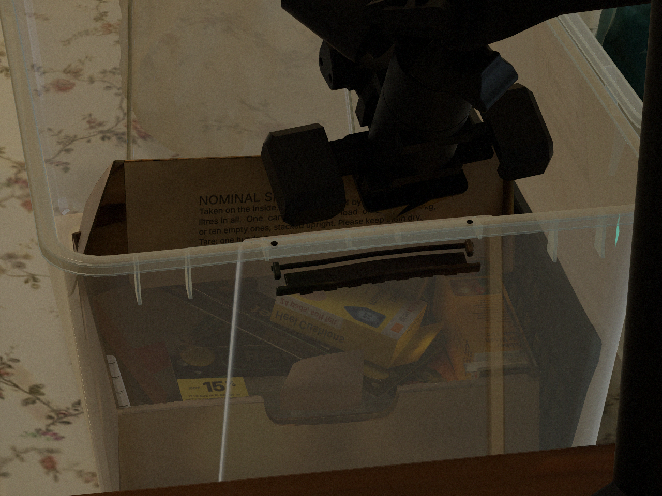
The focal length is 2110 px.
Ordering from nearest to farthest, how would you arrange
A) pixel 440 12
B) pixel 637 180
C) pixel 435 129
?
pixel 637 180 → pixel 440 12 → pixel 435 129

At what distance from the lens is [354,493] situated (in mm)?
1327

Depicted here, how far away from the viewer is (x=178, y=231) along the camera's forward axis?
1.44m

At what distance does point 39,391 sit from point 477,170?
367mm

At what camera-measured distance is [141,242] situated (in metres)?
1.43

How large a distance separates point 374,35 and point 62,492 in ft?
1.32

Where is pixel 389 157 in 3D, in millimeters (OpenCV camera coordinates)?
(38, -58, 1351)

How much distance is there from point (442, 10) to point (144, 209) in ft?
0.99

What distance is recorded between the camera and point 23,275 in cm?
169.5

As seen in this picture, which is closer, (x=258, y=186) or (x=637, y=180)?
(x=637, y=180)

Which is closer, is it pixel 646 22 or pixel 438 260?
pixel 438 260

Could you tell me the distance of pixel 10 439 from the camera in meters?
1.50

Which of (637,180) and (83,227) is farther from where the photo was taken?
(83,227)

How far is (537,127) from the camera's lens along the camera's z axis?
4.564ft

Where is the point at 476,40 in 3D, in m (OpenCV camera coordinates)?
(0.085, -0.121, 1.233)

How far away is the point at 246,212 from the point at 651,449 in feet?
2.05

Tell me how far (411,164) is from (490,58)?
113mm

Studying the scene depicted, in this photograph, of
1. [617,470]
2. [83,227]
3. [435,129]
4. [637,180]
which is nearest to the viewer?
[637,180]

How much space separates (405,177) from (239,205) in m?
0.14

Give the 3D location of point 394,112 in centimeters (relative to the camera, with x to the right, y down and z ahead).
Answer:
(3.9, -8.4, 131.1)

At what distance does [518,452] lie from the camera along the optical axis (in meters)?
1.36

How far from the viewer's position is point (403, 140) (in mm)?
1319

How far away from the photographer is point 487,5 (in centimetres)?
121.6
